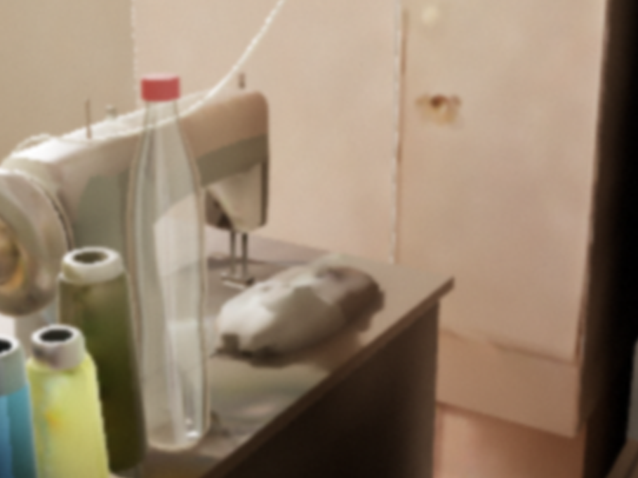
| camera-nearest of the spot at pixel 507,142 and the crumpled grey-white cloth seen at 243,321 | the crumpled grey-white cloth seen at 243,321 |
| camera-nearest of the spot at pixel 610,248 and the clear plastic bottle seen at 177,396 | the clear plastic bottle seen at 177,396 |
| camera-nearest of the spot at pixel 222,363 and the spot at pixel 57,356 | the spot at pixel 57,356 |
| camera-nearest of the spot at pixel 102,399 and the spot at pixel 561,403 | the spot at pixel 102,399 |
